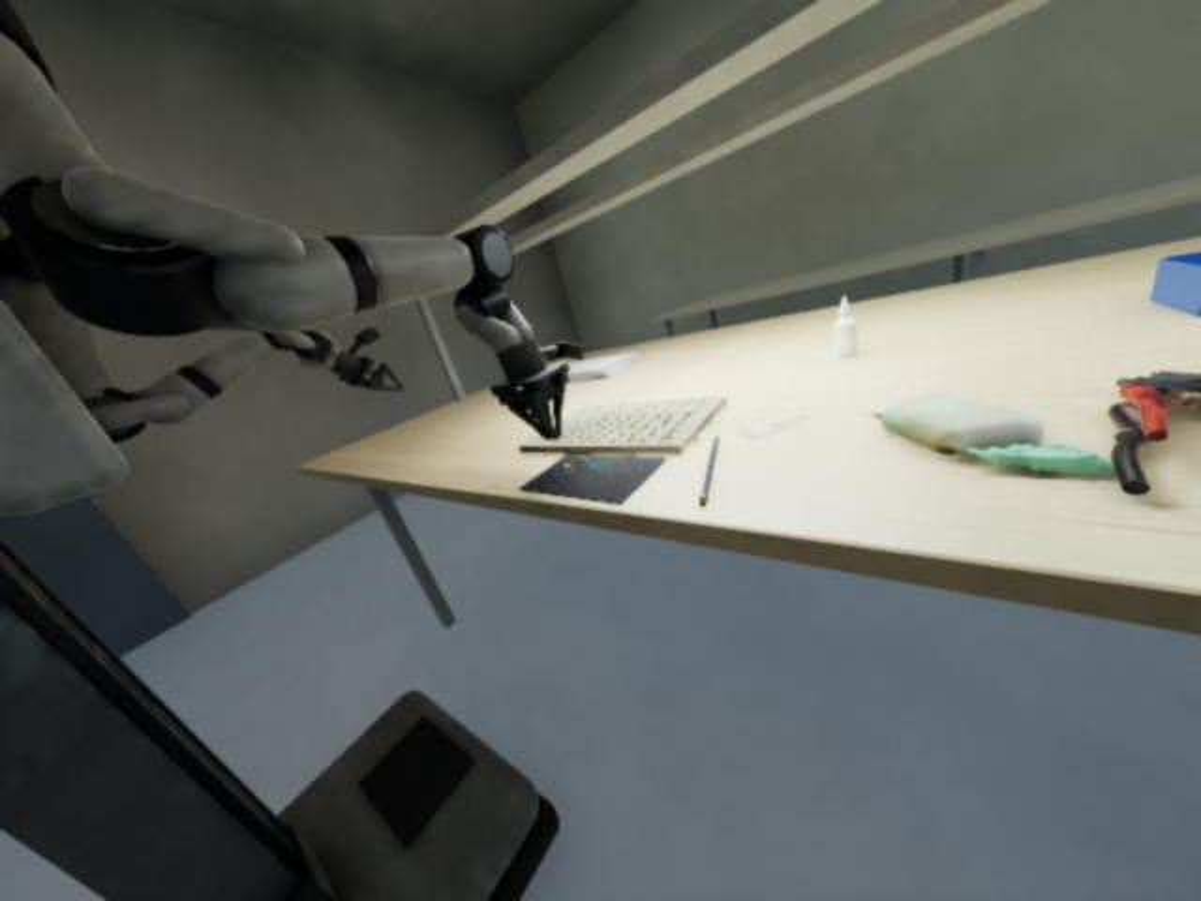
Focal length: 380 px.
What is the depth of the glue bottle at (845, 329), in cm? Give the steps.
True span: about 10.5 cm
Edge pixels: (845, 296), (845, 358)
Apparent span = 358 - 296 = 62 px
Distance = focal length * true span / apparent span = 380 * 10.5 / 62 = 64.4 cm
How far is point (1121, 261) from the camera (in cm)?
78.5
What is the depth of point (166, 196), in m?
0.240
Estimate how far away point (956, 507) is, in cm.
28.1
